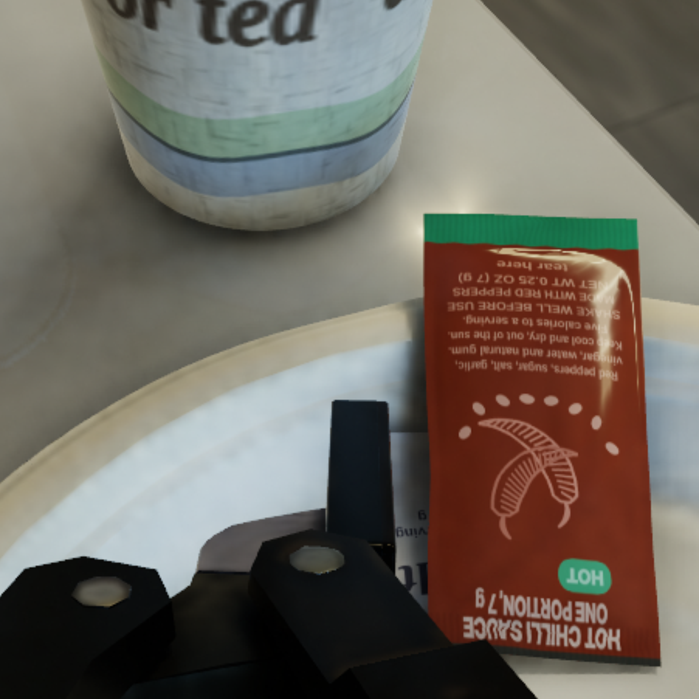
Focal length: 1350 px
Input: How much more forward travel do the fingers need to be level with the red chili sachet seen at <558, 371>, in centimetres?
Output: Close to 5.3 cm.
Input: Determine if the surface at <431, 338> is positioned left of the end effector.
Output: Yes.
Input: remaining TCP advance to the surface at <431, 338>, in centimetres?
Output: 5.9 cm along the approach axis.
